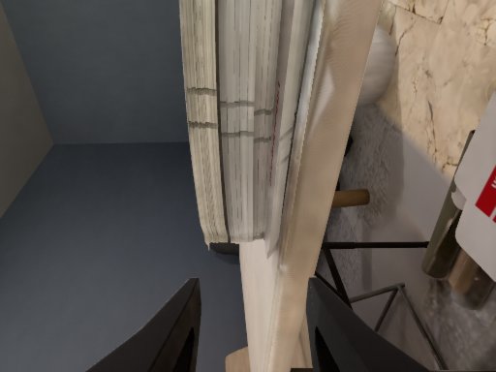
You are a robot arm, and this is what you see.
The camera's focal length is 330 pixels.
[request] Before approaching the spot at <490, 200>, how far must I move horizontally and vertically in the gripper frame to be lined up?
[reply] 233 millimeters right / 76 millimeters down
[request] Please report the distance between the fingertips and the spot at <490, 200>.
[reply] 318 millimeters
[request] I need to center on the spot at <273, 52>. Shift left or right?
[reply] right
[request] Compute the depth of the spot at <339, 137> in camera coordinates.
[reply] 320 millimeters
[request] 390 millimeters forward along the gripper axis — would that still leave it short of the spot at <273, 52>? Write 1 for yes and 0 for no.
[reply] 0
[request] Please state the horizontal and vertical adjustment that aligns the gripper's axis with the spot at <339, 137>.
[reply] 86 millimeters right / 20 millimeters down
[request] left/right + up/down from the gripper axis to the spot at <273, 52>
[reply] 21 millimeters right / 54 millimeters up
